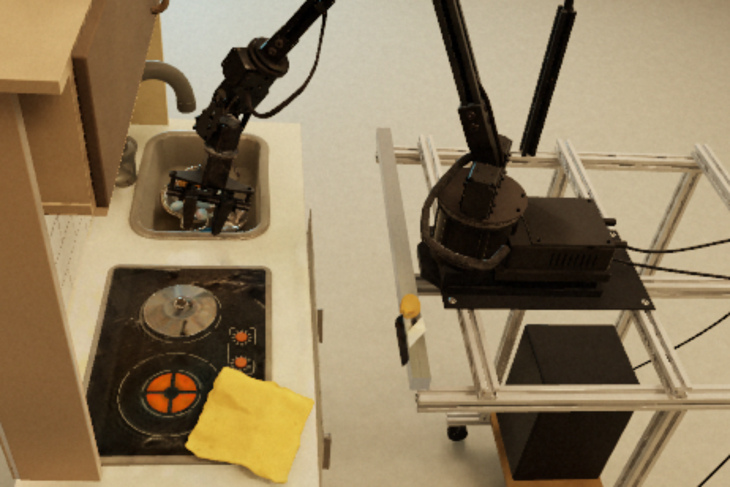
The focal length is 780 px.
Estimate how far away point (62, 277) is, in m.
0.87
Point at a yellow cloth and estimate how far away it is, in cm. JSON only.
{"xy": [234, 432], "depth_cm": 77.8}
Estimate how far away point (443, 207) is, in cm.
83.9
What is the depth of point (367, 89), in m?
2.67
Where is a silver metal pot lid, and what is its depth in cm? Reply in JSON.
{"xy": [182, 312], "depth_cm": 89.4}
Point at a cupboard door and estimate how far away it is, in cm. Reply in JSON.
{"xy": [106, 78], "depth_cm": 53.0}
